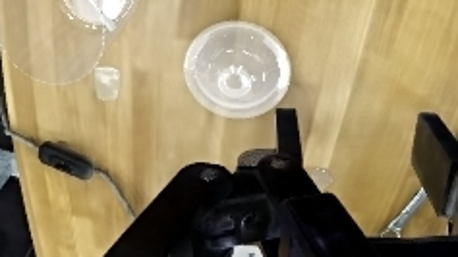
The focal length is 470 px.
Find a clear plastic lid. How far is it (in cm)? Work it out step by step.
Location: (219, 74)
Opposite edges: (184, 69), (291, 69)
Apparent size = 291 − 184 = 107 px
Actual size ≈ 9.3 cm
Depth = focal length × actual size ÷ apparent size = 470 × 9.3 ÷ 107 = 40.9 cm
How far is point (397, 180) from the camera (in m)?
0.469
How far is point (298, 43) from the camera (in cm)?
39.4
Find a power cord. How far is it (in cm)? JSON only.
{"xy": [74, 163], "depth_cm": 45.8}
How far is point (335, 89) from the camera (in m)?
0.417
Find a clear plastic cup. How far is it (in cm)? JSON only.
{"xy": [60, 35], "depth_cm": 36.2}
